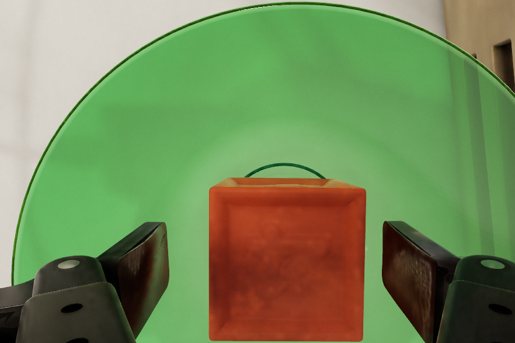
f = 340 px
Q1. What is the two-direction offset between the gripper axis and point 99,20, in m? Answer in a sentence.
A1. Aligning the claw with point 99,20 in gripper coordinates takes 0.083 m left and 0.093 m up.

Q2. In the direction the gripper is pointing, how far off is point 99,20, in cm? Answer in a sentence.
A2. Only counting the approach direction, point 99,20 is forward of the fingertip plane by 5.6 cm.

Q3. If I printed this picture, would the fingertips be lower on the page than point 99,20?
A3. Yes.

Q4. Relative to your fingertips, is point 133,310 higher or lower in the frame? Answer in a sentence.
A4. Point 133,310 is lower in the frame.

